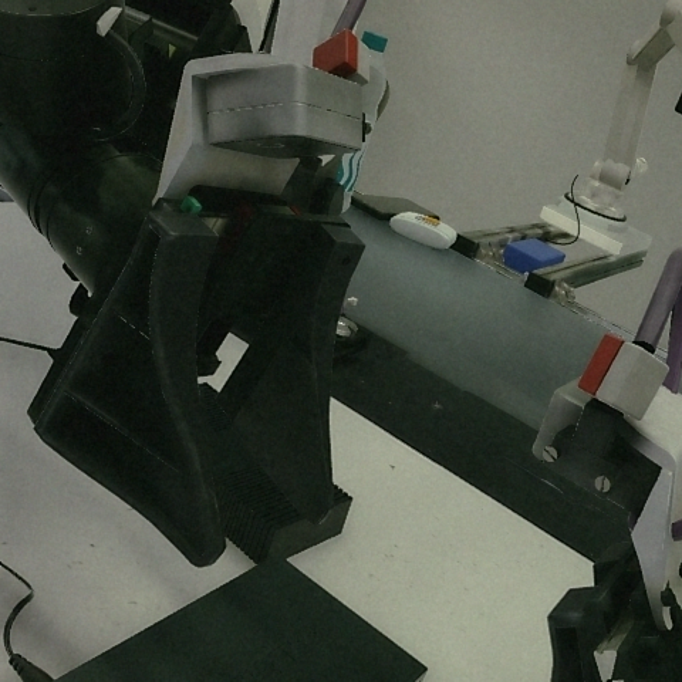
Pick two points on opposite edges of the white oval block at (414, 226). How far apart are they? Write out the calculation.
Physical span ≈ 8.8 cm
Endpoints: (392, 218), (454, 241)
Apparent span = √((454 − 392)² + (241 − 218)²) = 66 px
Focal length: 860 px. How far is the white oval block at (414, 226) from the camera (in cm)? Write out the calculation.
Depth = focal length × physical span / apparent span = 860 × 8.8 / 66 = 114.7 cm
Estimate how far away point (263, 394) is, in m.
0.372
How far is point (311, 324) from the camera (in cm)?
35.9
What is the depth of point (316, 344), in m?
0.361
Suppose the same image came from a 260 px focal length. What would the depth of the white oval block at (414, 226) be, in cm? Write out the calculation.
Depth = focal length × physical span / apparent span = 260 × 8.8 / 66 = 34.7 cm
